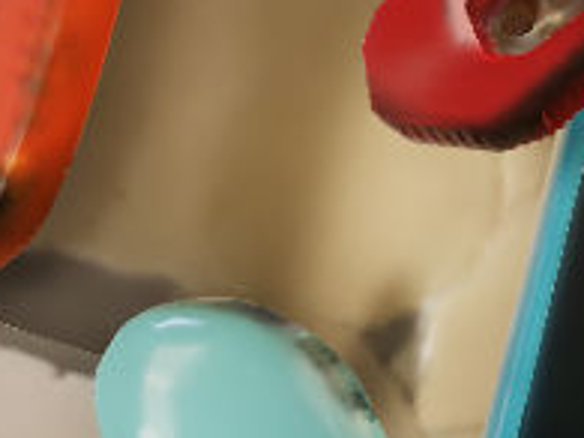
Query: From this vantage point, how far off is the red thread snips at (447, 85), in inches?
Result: 3.8 inches
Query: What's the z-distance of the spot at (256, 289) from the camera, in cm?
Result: 15.0 centimeters
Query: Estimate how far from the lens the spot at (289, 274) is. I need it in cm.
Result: 14.9 centimeters
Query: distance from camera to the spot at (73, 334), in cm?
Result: 15.8 centimeters
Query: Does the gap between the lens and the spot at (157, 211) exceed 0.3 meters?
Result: No
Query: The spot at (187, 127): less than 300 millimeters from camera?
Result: Yes
